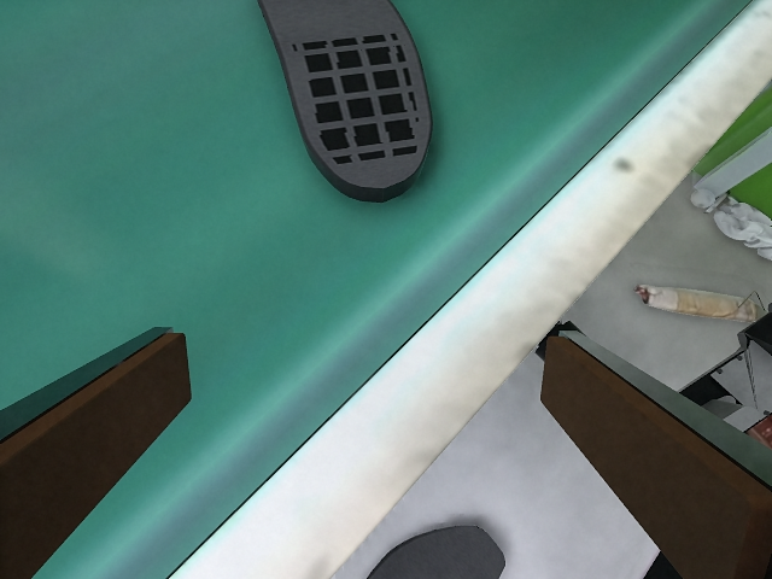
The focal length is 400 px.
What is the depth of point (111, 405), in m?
0.057
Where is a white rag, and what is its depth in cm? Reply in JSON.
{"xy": [755, 222], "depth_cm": 52.3}
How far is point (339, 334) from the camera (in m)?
0.147
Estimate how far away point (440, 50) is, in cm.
19.5
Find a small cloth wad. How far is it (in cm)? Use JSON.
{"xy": [702, 199], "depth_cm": 53.6}
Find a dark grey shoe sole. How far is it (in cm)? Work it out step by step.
Location: (385, 99)
Opposite edges: (293, 110), (423, 68)
Apparent span = √((423 − 293)² + (110 − 68)²) = 137 px
True span ≈ 6.0 cm
Distance = focal length × true span / apparent span = 400 × 6.0 / 137 = 17.5 cm
